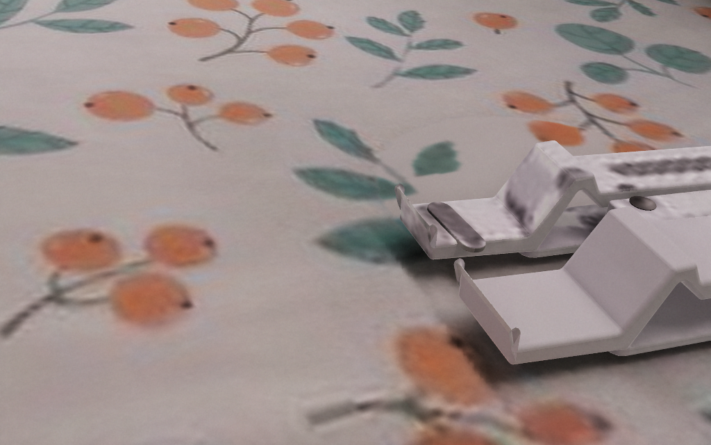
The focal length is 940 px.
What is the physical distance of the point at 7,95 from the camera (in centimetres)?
30.0

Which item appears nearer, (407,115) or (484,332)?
(484,332)

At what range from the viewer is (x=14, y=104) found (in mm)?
295

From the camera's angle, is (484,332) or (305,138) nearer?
(484,332)

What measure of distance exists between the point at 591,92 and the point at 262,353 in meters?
0.206

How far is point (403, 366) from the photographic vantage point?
8.25 inches

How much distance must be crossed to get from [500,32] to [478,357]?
22.5cm

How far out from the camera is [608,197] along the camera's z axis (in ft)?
0.812

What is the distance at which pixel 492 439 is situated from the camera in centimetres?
19.3

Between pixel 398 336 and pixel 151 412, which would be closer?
pixel 151 412

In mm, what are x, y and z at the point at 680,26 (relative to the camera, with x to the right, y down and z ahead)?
(154, -92, 444)

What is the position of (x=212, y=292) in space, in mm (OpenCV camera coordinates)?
(-34, 17, 225)

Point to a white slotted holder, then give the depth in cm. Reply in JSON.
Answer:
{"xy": [637, 231], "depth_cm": 22.0}

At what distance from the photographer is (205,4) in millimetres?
393

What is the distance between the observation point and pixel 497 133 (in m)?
0.320

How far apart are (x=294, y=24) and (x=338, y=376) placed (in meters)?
0.215

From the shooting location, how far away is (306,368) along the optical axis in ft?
0.674

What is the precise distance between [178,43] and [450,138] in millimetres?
114
